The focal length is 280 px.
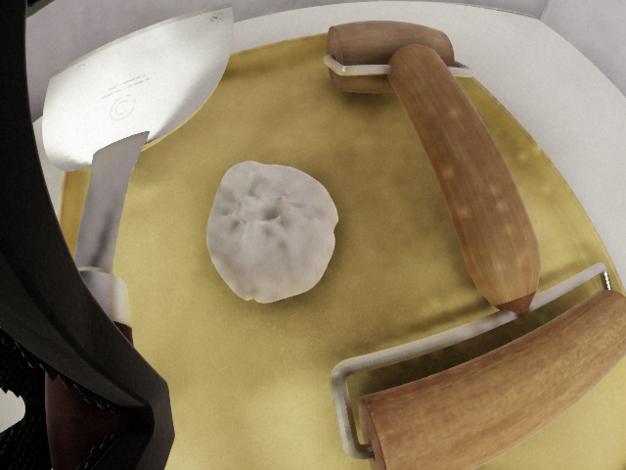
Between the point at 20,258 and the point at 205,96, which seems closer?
the point at 20,258

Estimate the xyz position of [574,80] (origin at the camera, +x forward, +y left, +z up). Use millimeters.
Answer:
(173, -272, 160)

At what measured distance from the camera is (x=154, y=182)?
10.6 cm

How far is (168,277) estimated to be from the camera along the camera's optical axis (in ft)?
0.292

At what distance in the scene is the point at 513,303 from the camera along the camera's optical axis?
0.063m

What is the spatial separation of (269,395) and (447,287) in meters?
0.067

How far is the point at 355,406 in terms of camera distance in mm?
72

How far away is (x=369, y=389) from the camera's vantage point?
75mm

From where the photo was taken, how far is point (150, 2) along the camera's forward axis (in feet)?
0.472

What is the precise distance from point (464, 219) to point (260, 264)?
5.7 cm

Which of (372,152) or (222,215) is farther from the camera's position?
(372,152)

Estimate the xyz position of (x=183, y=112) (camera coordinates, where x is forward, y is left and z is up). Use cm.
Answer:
(7.6, 4.0, 3.8)

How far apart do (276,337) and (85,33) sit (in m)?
0.264

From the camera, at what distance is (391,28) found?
9.7 centimetres

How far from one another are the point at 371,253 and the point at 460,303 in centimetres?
3.6

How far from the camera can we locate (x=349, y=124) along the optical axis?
0.118 m

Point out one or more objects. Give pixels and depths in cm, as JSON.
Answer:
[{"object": "metal scraper spatula", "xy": [143, 70], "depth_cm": 7.9}, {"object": "white dough bun", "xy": [279, 230], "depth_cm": 6.8}, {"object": "wooden double-ended rolling pin", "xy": [415, 60], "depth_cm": 8.5}]

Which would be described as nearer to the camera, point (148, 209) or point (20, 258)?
point (20, 258)
